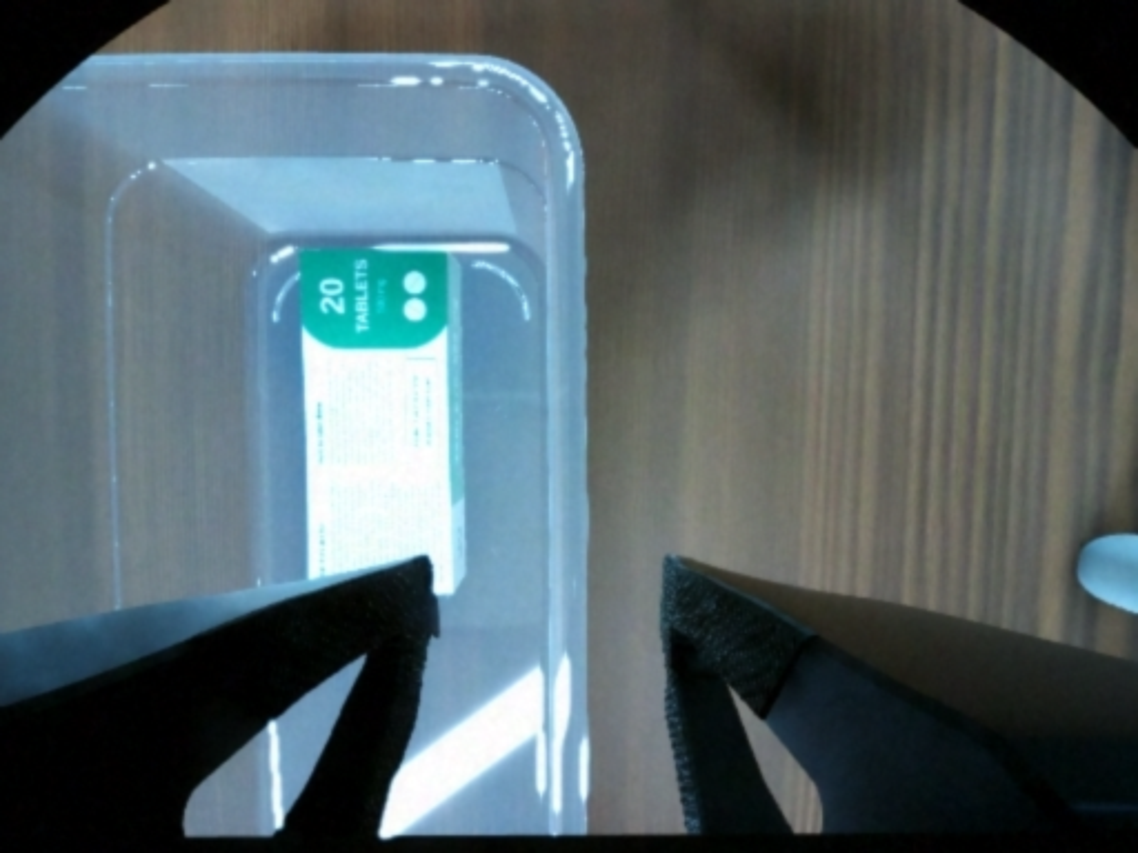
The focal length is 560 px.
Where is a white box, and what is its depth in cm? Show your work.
Pixel: (358, 416)
Endpoints: (306, 422), (461, 418)
Span in pixels = √((461 - 306)² + (422 - 418)²) = 155 px
Actual span ≈ 5.2 cm
Distance = focal length · actual span / span in pixels = 560 · 5.2 / 155 = 18.8 cm
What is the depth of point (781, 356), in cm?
21.7
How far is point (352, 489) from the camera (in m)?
0.194
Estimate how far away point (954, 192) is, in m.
0.214
